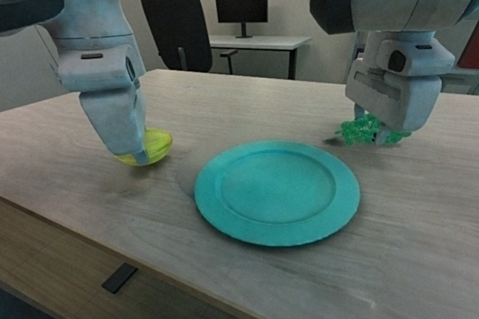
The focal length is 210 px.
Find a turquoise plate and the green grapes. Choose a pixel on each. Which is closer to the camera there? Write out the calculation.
Turquoise plate: pixel (251, 190), depth ~ 31.7 cm
Green grapes: pixel (349, 134), depth ~ 41.3 cm
Depths: 31.7 < 41.3
Closer to the camera: turquoise plate
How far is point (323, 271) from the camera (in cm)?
22.5
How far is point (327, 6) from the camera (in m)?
0.23
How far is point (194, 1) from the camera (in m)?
1.41
